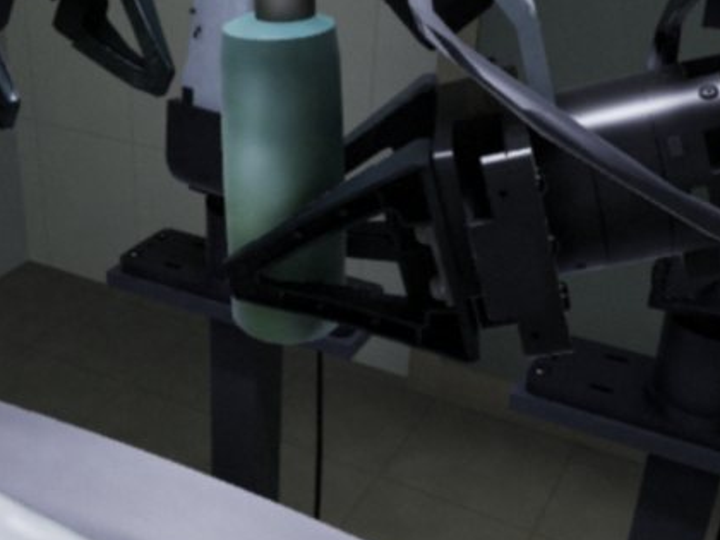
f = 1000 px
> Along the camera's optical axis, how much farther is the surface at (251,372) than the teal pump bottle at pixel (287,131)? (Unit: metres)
0.462 m
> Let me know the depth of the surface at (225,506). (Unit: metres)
0.708 m
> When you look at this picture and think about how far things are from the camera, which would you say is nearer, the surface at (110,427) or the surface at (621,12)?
the surface at (621,12)
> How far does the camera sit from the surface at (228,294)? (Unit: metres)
0.727 m
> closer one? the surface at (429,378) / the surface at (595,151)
the surface at (595,151)
